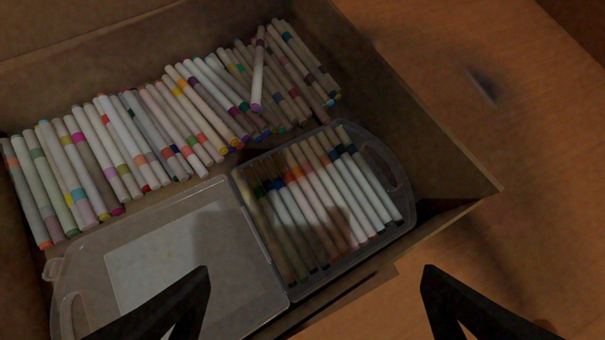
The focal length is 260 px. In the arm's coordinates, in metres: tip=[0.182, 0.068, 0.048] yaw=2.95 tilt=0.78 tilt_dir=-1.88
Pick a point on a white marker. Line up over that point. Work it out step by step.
White marker: at (297, 194)
Going straight down, the gripper lands at: (293, 274)
Offset right in the image ≈ 0.002 m
Offset up in the image ≈ 0.076 m
Image right, in the arm's axes = (cos(yaw), sin(yaw)) = (cos(2.95), sin(2.95)) = (-0.982, 0.190)
Image up, in the arm's axes = (-sin(yaw), cos(yaw)) = (-0.190, -0.982)
Move = offset right * image right + offset up * image up = 0.002 * (-0.982, 0.190) + 0.076 * (-0.190, -0.982) = (-0.016, -0.074) m
New position = tip + move = (0.182, 0.068) + (-0.016, -0.074) = (0.166, -0.006) m
Distance to move = sqrt((-0.016)^2 + (-0.074)^2) = 0.076 m
Lined up already (within 0.02 m)? 0.076 >= 0.02, so no
